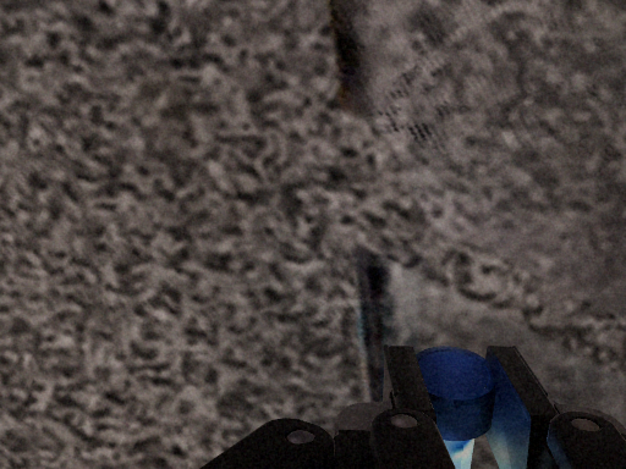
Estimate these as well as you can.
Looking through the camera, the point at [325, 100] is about 20.1 cm away.
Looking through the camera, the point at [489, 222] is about 20.9 cm away.
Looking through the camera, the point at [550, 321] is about 21.6 cm away.
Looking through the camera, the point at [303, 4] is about 19.5 cm away.
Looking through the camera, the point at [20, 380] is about 22.5 cm away.
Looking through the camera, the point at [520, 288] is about 21.4 cm away.
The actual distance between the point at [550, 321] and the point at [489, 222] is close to 3.8 cm.
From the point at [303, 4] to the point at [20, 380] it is 15.0 cm.
